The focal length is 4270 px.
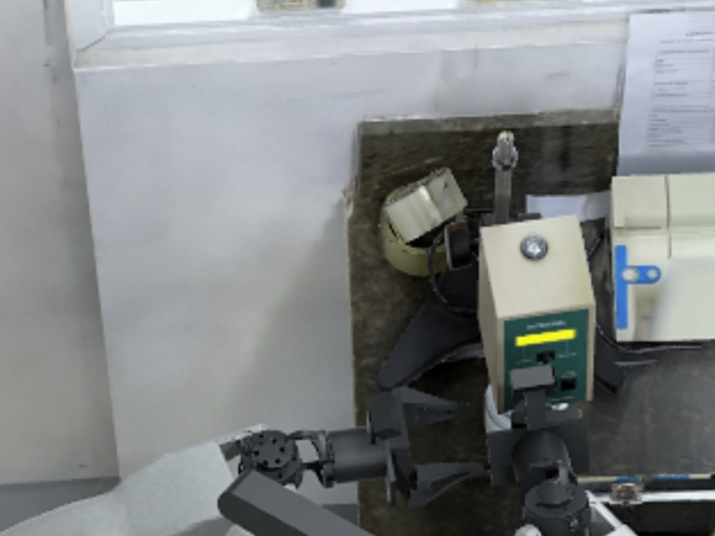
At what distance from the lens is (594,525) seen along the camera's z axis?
431.2 centimetres

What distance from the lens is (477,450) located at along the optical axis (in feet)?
15.47

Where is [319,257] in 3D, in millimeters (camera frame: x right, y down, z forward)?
(-44, -12, 5022)

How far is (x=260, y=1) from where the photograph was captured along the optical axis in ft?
14.91

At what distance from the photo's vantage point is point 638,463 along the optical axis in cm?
470.7

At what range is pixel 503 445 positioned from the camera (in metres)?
4.38

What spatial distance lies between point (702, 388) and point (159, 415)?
0.91 metres

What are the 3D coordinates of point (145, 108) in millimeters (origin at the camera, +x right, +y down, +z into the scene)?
(-232, -174, 4675)

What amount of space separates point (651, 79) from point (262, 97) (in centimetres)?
42.4

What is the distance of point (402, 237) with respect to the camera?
15.579 ft

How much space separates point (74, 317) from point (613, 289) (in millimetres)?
782

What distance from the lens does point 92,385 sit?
17.728 feet

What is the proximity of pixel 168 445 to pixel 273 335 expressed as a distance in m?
0.34

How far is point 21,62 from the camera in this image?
4650 mm

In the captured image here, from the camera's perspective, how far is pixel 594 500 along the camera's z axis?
4303mm

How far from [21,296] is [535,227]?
96.4cm

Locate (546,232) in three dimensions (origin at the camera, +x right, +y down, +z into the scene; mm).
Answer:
(194, -37, 4400)
